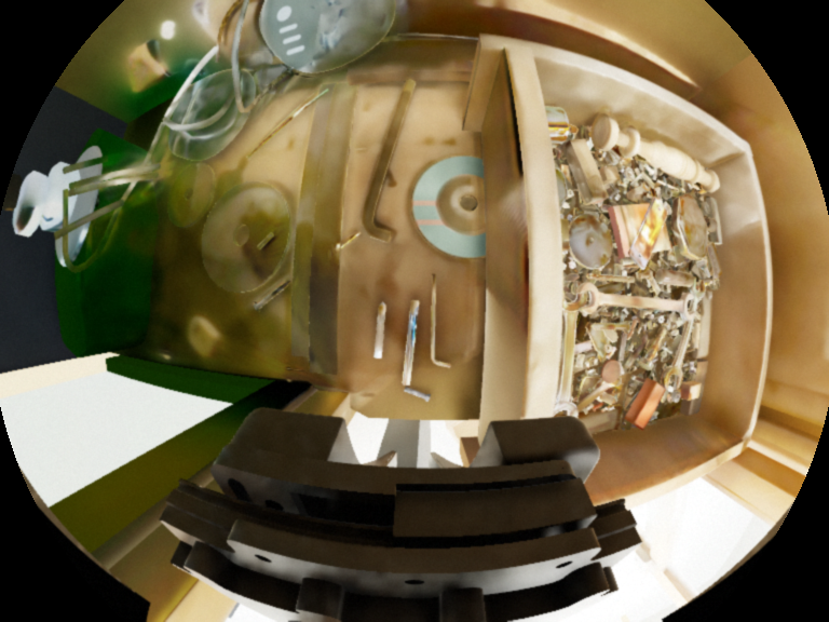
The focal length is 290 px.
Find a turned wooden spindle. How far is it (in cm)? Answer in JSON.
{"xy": [681, 168], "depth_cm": 16.6}
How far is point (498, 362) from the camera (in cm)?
19.1
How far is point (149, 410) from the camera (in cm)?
19.1
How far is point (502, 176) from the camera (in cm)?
17.1
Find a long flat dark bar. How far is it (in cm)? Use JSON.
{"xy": [331, 163], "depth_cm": 25.1}
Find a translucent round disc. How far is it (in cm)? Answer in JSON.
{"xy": [240, 260], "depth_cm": 25.7}
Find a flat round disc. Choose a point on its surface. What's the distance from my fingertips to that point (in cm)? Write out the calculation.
Where the fingertips would meet: at (412, 457), depth ~ 14.8 cm
Flat round disc: at (465, 235), depth ~ 24.8 cm
Ahead = object depth - fingertip depth = 24.8 - 14.8 = 10.0 cm
Right of the fingertips ~ 4.6 cm
Down from the fingertips ~ -14.6 cm
Distance = sqrt(ahead**2 + right**2 + down**2) = sqrt(10.0**2 + 4.6**2 + (-14.6)**2) = 18.3 cm
